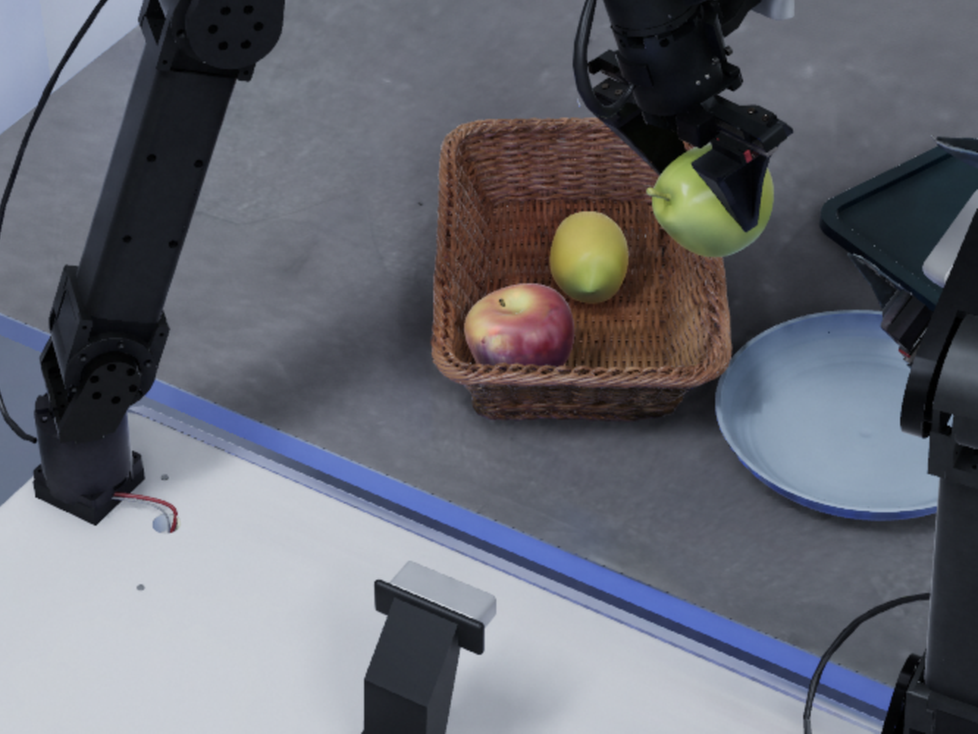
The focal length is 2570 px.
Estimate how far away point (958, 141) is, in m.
1.577
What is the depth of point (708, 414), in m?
1.747
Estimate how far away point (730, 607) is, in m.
1.610
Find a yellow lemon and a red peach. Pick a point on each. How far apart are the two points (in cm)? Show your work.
Yellow lemon: at (596, 267), depth ≈ 178.5 cm
Red peach: at (539, 336), depth ≈ 170.8 cm
Difference across the image ≈ 6.7 cm
Depth difference = 178.5 - 170.8 = 7.7 cm
Straight-line distance = √(difference across the image² + depth difference²) = √(6.7² + 7.7²) = 10.2 cm
